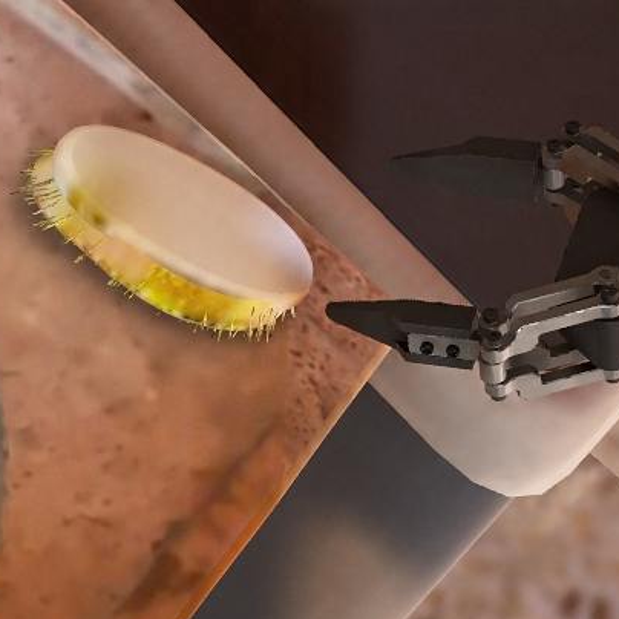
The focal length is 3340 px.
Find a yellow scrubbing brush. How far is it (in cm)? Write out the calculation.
Location: (178, 241)
Edges: (127, 292), (204, 164)
Span in pixels = √((204 − 127)² + (292 − 164)²) = 149 px
Physical span ≈ 6.1 cm
Depth = focal length × physical span / span in pixels = 3340 × 6.1 / 149 = 136.7 cm
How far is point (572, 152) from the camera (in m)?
1.295
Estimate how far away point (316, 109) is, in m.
1.471
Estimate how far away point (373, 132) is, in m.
1.477
